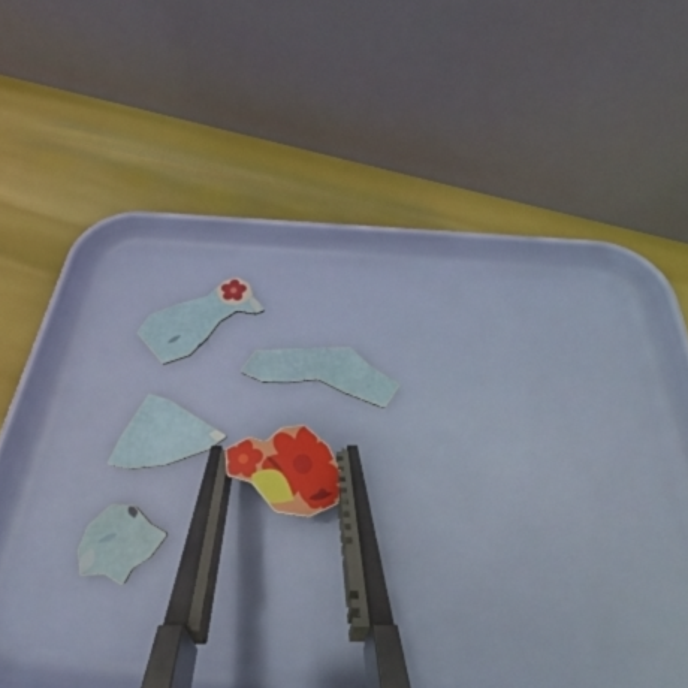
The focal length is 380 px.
What is the depth value of the light blue tray seen at (621, 622)? 0.145 m
nearer the camera? point (443, 664) or point (226, 298) Point (443, 664)
Work out how far point (450, 308) is from point (241, 338). 0.105 m
Based on this photo, what's the distance between the light blue tray seen at (621, 622) and point (317, 329)? 0.164 m
I'd like the distance from the camera to point (241, 338). 0.179 m
